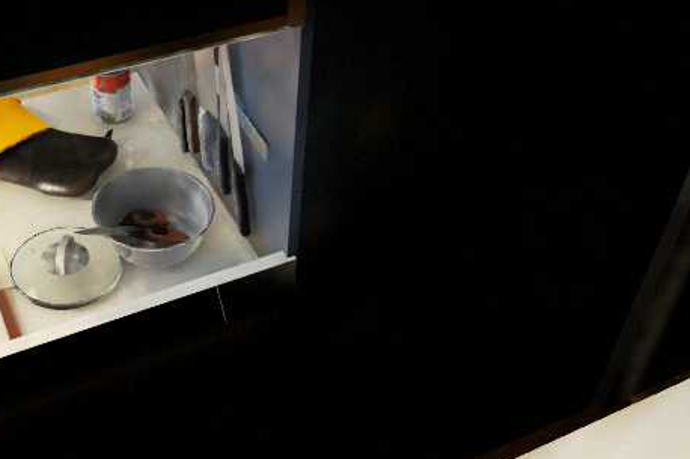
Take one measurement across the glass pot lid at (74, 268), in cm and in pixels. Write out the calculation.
Physical span ≈ 17.3 cm
Opposite edges: (10, 268), (121, 268)
Apparent span = 121 − 10 = 111 px
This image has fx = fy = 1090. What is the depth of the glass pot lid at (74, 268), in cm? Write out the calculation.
Depth = focal length × physical span ÷ apparent span = 1090 × 17.3 ÷ 111 = 169.9 cm
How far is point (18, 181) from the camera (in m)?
1.864
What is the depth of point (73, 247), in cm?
176.6
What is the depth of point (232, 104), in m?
1.677
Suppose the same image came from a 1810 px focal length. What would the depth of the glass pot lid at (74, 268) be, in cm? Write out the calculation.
Depth = focal length × physical span ÷ apparent span = 1810 × 17.3 ÷ 111 = 282.1 cm
